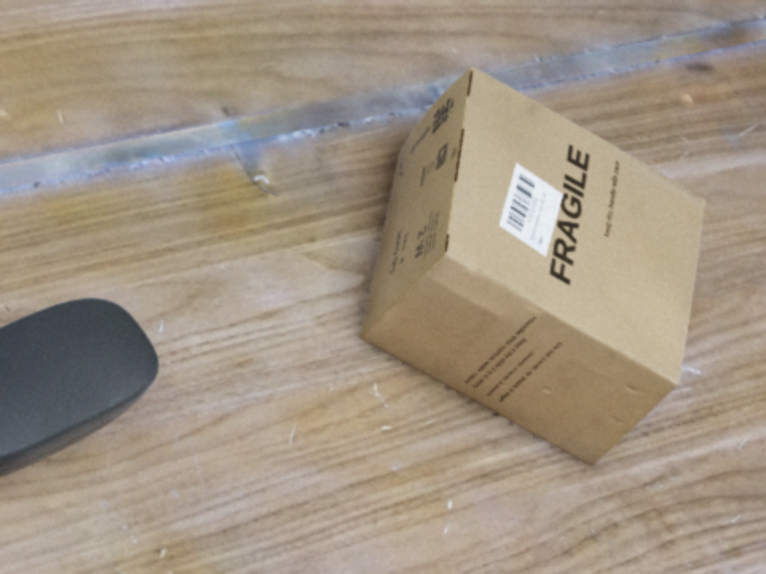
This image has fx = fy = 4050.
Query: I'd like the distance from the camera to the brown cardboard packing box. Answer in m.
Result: Roughly 2.17 meters.
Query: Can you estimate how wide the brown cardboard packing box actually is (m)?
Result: Close to 0.19 meters.
